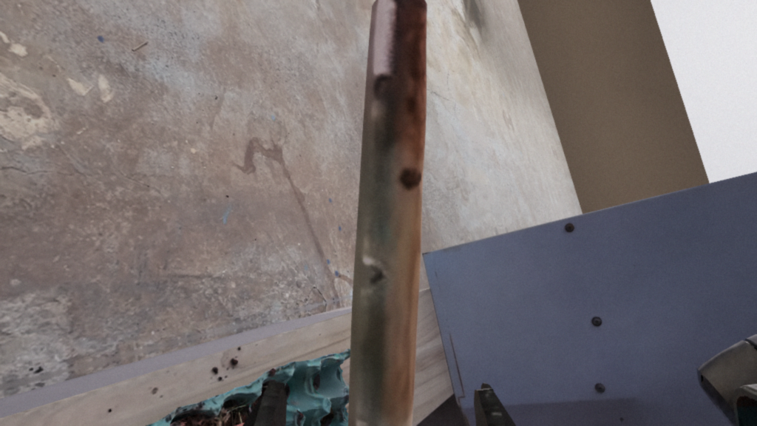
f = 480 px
Looking at the wooden stick and pixel <364, 276>, the one closer to the robot's fingers is pixel <364, 276>.
Looking at pixel <361, 218> and pixel <210, 418>, the one closer to the robot's fingers is pixel <361, 218>.
